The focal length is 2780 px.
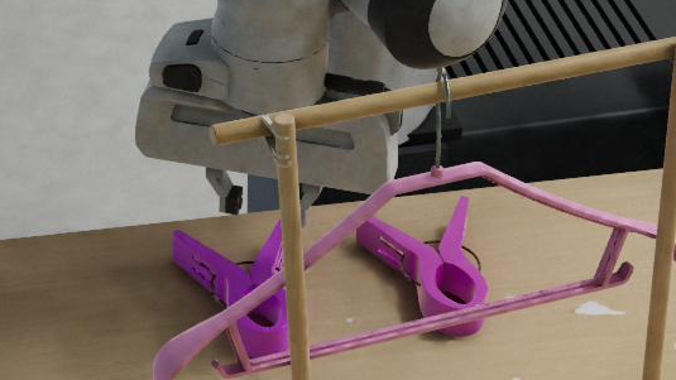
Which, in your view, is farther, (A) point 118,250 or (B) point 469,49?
(A) point 118,250

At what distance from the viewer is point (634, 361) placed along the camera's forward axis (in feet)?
7.039

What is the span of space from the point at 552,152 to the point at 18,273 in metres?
0.597

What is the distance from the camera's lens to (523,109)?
258.4 cm

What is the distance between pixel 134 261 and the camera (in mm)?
2227

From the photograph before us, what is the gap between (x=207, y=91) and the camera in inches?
81.66

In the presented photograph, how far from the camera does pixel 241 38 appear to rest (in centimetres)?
203.7

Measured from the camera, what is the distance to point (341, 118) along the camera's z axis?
176.6 centimetres

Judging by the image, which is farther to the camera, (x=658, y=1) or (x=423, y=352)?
(x=658, y=1)

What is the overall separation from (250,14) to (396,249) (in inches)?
12.25

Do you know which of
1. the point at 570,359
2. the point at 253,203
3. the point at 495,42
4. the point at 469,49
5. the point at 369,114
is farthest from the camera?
the point at 495,42

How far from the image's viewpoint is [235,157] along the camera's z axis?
2.122 m

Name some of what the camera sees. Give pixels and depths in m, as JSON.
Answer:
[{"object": "purple clothes peg", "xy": [450, 279], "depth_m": 2.200}, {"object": "pink clothes hanger", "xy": [604, 268], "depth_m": 1.945}]

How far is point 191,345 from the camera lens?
181.3 cm

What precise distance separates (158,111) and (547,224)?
365mm

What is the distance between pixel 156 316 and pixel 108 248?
0.097 metres

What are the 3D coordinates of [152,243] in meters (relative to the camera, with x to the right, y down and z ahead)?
(-0.150, 0.043, 2.248)

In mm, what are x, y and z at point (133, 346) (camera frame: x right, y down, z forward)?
(-157, 121, 2140)
